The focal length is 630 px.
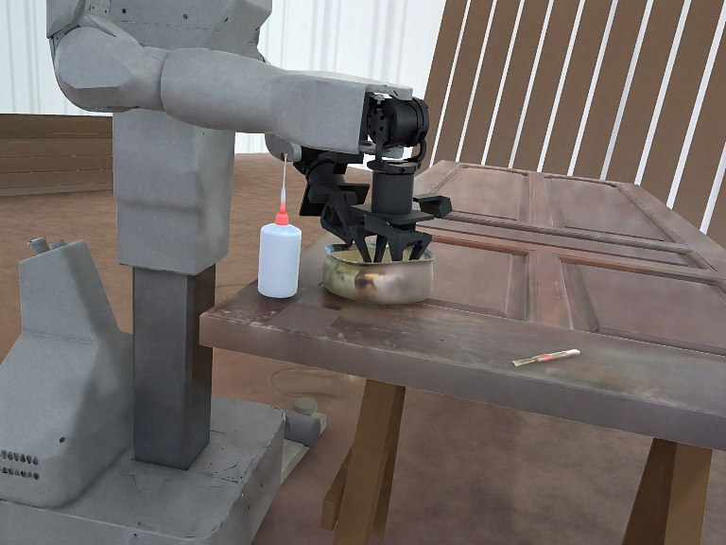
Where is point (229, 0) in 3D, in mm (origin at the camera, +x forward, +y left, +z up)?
(991, 209, 425)

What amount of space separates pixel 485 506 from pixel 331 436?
49.4cm

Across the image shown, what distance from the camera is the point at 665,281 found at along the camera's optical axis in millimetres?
1152

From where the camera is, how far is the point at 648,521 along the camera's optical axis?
4.108ft

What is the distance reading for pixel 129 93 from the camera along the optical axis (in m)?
0.86

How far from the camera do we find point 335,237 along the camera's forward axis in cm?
120.7

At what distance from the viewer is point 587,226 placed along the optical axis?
1.61 metres

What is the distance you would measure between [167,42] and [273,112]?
1.050 ft

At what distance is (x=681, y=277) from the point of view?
1.20 meters

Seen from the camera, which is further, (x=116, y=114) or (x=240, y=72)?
(x=116, y=114)

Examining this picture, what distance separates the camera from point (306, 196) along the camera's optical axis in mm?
977

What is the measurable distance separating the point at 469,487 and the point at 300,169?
3.548ft

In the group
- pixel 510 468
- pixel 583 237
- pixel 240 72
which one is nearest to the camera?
pixel 240 72

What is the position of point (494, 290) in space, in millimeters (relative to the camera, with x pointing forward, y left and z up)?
(989, -205, -29)

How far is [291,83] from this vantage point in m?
0.81

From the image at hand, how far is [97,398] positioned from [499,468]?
1142mm

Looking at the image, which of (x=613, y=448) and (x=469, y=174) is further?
(x=469, y=174)

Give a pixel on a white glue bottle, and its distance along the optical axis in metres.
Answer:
(275, 270), 0.824 metres
